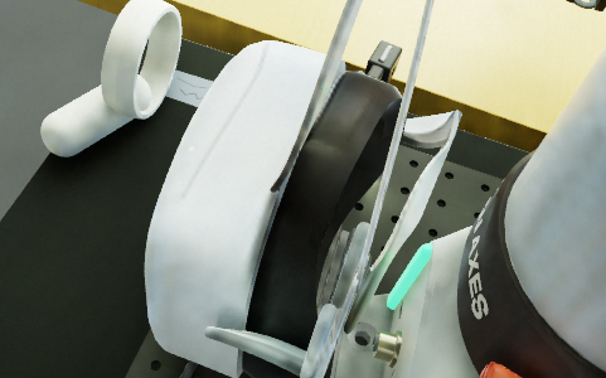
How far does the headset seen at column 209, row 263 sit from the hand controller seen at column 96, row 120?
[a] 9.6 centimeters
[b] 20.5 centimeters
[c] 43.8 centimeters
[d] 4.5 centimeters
[b] 20.5 centimeters
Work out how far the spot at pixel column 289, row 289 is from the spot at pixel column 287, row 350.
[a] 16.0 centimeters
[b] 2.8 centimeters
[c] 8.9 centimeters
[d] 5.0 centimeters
[b] 2.8 centimeters
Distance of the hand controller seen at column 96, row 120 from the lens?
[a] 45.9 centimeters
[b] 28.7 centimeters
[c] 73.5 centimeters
[a] 45.9 centimeters
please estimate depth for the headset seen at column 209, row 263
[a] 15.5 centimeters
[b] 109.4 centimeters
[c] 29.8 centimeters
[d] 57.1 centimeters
[c] 29.8 centimeters
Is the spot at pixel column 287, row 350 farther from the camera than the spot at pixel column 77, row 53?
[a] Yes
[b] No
[b] No
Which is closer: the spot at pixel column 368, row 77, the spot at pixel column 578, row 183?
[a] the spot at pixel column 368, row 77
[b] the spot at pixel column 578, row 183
[b] the spot at pixel column 578, row 183
